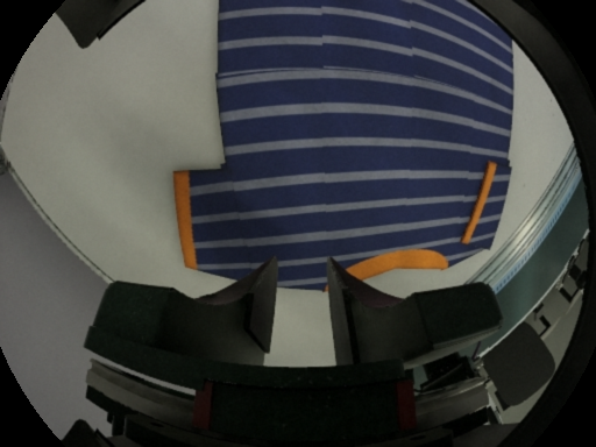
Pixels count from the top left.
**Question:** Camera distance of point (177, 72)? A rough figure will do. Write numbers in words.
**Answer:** twelve centimetres

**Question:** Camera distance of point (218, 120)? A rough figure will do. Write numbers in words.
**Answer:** fifteen centimetres

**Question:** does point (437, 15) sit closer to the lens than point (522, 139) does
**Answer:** yes

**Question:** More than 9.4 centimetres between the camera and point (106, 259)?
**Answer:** yes

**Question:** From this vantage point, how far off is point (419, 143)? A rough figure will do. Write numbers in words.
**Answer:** sixteen centimetres

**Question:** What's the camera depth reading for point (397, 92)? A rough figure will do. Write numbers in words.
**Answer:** fourteen centimetres

